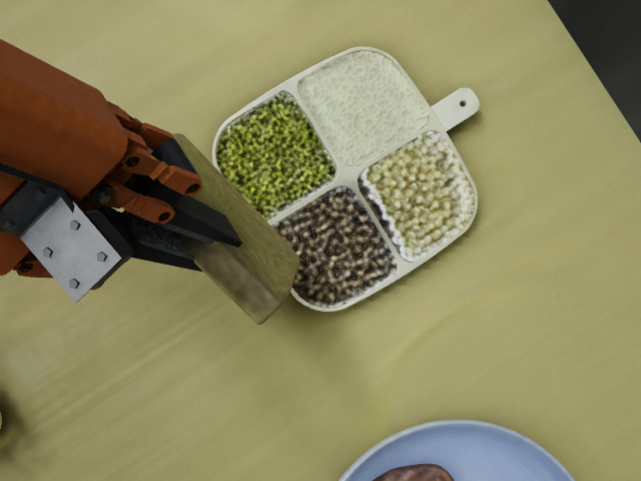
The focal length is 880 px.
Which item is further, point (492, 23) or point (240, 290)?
point (492, 23)

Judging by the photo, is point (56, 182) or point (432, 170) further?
point (432, 170)

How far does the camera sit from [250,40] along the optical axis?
0.657 meters

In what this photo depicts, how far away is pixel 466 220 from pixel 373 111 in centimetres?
10.5

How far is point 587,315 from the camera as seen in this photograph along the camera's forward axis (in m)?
0.668

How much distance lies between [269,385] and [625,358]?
0.271 meters

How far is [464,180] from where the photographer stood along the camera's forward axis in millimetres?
647

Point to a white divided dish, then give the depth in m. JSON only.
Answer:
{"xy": [442, 111], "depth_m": 0.650}

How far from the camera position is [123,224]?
412 mm

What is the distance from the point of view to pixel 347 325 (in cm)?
64.2

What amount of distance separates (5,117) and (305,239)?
35.0 centimetres

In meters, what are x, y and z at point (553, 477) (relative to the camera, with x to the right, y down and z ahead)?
(0.167, 0.170, 0.632)

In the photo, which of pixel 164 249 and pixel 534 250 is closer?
pixel 164 249

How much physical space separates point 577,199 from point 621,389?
0.147 meters

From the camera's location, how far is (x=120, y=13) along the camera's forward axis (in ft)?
2.118

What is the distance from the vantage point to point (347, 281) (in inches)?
24.83

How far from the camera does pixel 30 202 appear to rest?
33.2 centimetres

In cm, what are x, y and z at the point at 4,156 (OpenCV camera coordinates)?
(-11.1, -2.9, 30.9)
